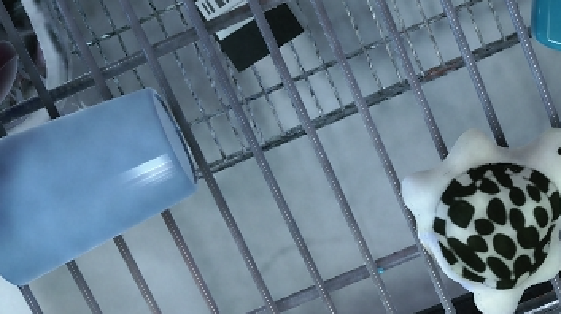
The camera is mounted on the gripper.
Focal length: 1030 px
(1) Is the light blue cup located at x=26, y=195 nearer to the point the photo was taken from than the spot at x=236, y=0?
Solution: Yes.
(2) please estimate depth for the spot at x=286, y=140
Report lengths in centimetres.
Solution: 96.3 centimetres.
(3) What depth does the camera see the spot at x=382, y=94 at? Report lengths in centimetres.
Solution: 95.2 centimetres.
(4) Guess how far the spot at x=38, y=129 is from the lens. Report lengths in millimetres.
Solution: 338 millimetres.
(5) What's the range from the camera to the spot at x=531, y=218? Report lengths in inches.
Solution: 13.4 inches.
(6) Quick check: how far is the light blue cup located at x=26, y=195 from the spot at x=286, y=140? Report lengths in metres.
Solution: 0.644 metres.
